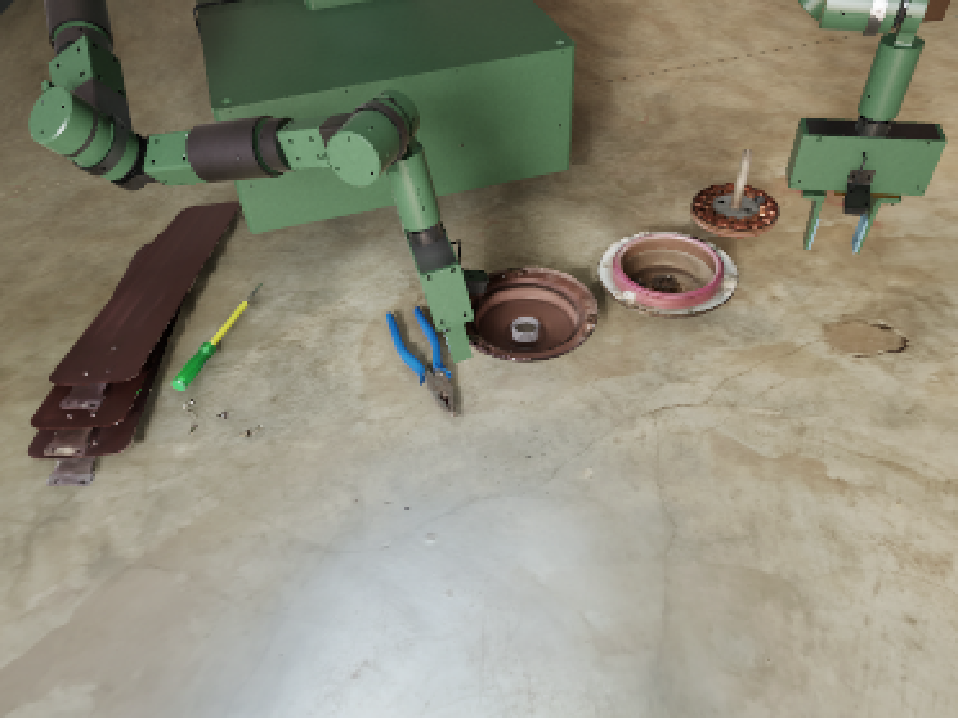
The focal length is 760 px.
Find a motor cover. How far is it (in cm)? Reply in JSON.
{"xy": [652, 258], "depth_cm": 113.5}
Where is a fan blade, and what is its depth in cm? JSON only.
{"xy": [153, 299], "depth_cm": 111.4}
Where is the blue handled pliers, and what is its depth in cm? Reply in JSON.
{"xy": [441, 389], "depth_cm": 96.9}
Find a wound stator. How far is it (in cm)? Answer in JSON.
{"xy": [753, 217], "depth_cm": 114.7}
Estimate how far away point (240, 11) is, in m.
1.23
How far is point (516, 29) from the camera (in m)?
1.12
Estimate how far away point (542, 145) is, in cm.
116.7
